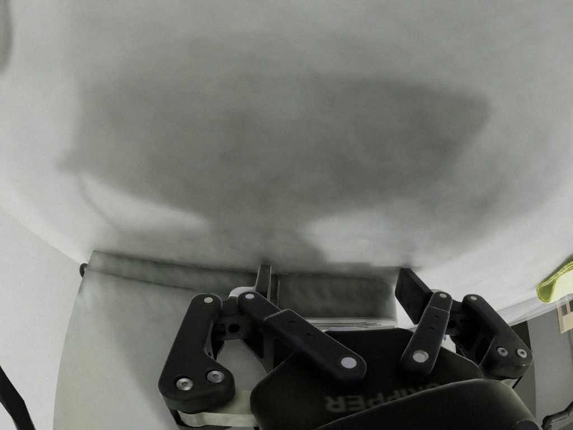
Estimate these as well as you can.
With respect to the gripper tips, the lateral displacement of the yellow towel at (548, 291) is 34.8 cm right.
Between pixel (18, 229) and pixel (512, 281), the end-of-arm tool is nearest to pixel (512, 281).
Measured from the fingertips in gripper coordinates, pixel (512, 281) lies 21.9 cm right, 3.9 cm down and 1.5 cm forward.
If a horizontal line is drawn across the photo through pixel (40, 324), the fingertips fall above it.
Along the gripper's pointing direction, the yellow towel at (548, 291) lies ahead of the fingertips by 2.4 cm.
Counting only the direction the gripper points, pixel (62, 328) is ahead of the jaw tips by 3.6 cm.
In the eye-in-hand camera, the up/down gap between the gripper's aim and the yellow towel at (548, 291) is 7.9 cm down.
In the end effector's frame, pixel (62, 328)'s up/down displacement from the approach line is 15.4 cm down.
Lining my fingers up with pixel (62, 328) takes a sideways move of 38.4 cm left.
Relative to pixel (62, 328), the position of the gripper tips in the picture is higher.
